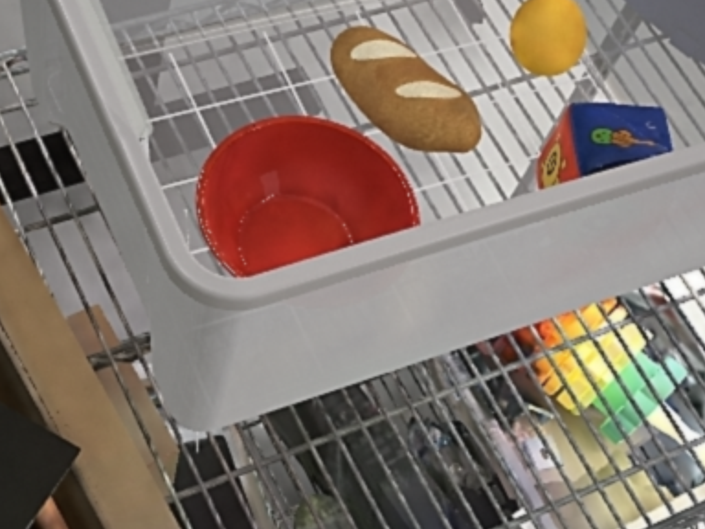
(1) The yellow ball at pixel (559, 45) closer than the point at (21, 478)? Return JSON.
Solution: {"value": false}
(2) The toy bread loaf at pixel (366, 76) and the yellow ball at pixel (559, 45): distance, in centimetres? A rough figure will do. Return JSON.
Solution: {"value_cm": 16}
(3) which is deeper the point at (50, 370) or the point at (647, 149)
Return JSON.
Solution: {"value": "point at (647, 149)"}
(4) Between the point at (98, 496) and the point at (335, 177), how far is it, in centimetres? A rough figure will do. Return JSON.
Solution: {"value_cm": 41}
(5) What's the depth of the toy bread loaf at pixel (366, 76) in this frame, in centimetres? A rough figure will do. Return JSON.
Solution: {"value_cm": 104}
